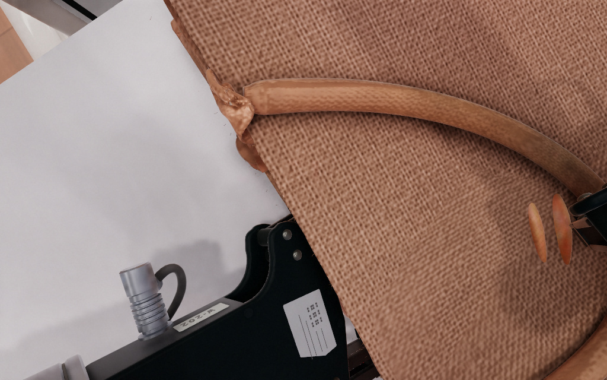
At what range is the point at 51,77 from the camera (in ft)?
0.778

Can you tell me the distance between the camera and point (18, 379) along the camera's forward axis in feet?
0.815

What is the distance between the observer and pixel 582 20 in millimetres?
184

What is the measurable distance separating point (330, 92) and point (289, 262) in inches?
2.89

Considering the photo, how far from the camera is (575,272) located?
0.176 meters

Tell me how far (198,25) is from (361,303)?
13.7cm

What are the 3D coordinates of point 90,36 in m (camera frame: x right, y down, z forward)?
(-0.145, -0.104, 0.234)

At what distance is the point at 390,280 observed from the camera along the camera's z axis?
15.8cm

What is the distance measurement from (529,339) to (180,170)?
8.75 inches

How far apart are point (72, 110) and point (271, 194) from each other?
0.150m

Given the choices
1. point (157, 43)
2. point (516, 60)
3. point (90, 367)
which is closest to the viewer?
point (90, 367)

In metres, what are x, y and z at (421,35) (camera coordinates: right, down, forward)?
(0.058, -0.076, 0.169)

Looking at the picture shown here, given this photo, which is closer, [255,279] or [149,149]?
[255,279]

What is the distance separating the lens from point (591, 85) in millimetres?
183

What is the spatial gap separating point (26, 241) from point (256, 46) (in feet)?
0.731

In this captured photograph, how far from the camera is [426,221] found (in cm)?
16.5

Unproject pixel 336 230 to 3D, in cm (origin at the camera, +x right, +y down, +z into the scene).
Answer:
(1.5, 1.8, 15.3)

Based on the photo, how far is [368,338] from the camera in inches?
5.96

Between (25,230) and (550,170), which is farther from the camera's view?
(25,230)

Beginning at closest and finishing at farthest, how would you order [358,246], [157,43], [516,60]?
[358,246] < [516,60] < [157,43]

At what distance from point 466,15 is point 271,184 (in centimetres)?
14.5

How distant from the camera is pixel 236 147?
0.231m
